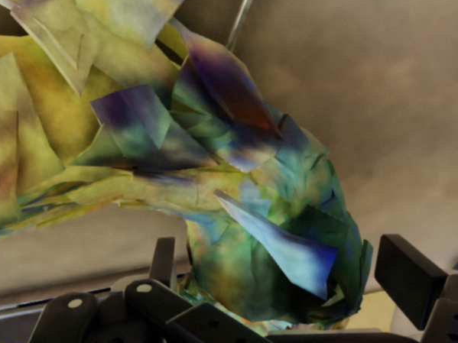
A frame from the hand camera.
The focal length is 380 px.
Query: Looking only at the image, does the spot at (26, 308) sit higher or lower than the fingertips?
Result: In the image, the spot at (26, 308) appears lower than the fingertips.
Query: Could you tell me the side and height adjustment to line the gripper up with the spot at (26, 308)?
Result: Slide 13.2 centimetres left and 5.3 centimetres down.
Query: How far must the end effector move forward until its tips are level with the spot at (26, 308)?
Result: Looks like 3.3 centimetres.
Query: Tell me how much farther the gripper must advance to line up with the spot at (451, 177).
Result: 1.2 centimetres or so.
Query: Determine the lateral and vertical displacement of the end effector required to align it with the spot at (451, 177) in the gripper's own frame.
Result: Move 8.6 centimetres right and 2.7 centimetres up.
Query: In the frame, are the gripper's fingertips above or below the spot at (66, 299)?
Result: In the frame, the gripper's fingertips are above the spot at (66, 299).
